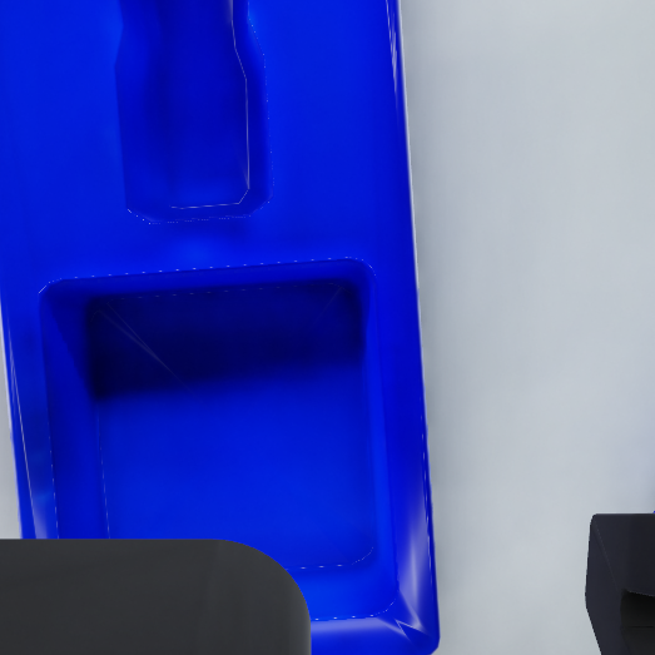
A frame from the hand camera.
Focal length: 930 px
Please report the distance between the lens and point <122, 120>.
Approximately 17 centimetres.
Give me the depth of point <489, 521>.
I'd say 20 centimetres.
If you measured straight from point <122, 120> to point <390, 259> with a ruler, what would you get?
About 6 centimetres, straight-line.
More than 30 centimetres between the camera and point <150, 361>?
No.
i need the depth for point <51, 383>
Point <51, 383> sits about 17 centimetres away.
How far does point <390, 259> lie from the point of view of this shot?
17 centimetres, roughly.
